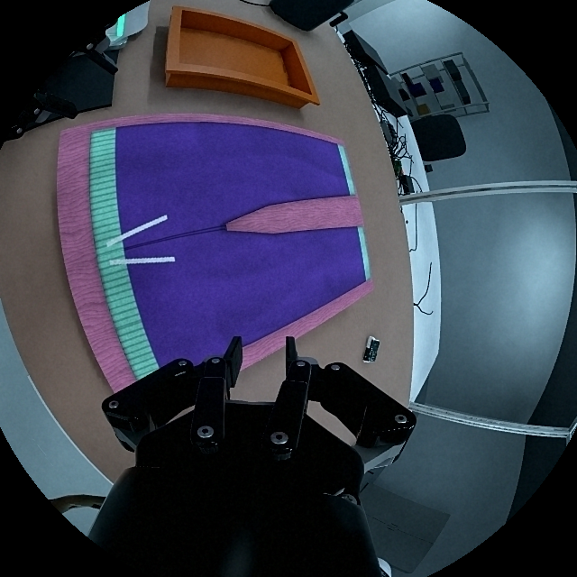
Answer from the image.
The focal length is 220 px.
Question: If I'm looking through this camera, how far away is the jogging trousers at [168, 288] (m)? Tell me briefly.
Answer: Around 0.215 meters.

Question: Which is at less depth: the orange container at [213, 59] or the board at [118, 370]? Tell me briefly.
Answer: The closer one is the board.

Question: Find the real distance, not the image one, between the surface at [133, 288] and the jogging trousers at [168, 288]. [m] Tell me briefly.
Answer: ~0.039 meters

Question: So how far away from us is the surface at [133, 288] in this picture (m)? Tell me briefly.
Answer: Estimated at 0.190 meters.

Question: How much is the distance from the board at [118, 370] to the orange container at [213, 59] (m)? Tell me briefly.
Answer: Around 0.590 meters.

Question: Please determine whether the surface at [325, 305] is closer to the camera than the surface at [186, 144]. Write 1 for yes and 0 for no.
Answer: 0

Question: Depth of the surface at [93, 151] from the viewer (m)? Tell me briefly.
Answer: That's 0.139 meters.

